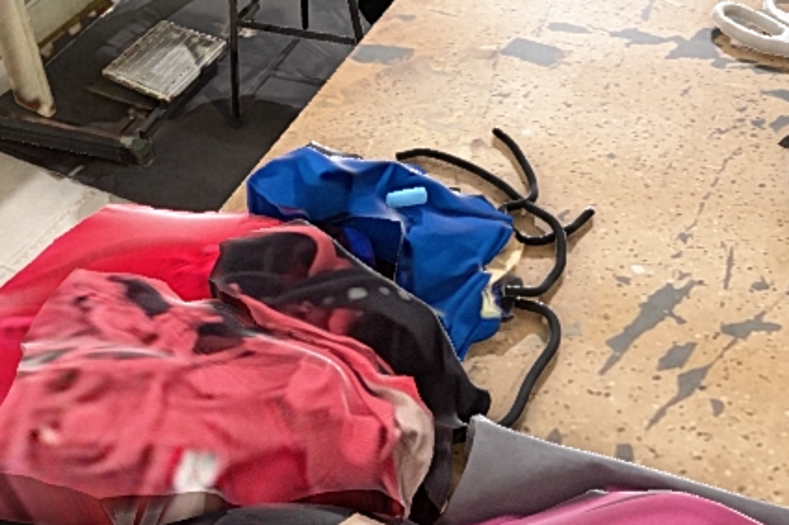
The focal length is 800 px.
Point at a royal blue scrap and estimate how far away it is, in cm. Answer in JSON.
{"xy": [461, 247], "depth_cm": 50.5}
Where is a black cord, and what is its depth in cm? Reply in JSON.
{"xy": [552, 344], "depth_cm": 46.6}
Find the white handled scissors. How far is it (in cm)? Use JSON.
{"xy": [786, 34], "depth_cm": 63.2}
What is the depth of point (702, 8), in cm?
70.0
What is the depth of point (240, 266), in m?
0.404
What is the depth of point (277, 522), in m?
0.311
